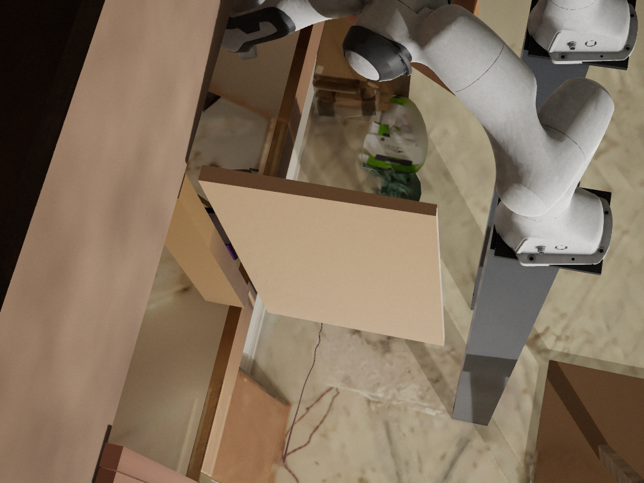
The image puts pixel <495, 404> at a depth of 3.27 m.
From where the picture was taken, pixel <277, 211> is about 1.38 m away.
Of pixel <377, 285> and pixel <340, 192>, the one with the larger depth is pixel <377, 285>.
